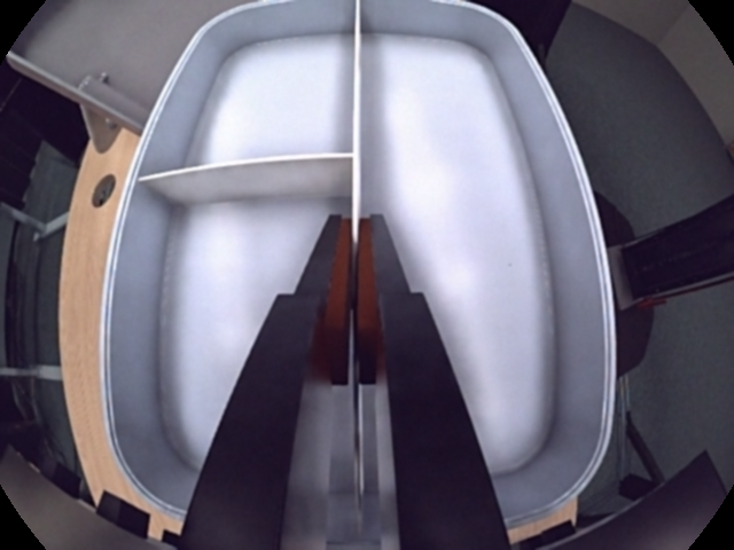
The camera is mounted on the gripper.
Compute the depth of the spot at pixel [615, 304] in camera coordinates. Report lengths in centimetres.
57.1
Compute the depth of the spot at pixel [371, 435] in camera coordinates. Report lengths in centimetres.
8.2
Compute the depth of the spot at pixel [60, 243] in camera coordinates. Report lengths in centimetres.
89.0
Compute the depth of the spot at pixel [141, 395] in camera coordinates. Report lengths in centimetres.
7.2
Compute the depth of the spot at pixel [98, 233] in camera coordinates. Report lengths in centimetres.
25.6
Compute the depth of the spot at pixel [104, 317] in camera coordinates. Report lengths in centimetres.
6.2
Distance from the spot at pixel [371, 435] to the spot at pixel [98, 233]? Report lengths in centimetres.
39.8
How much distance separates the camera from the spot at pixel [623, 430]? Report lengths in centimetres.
75.2
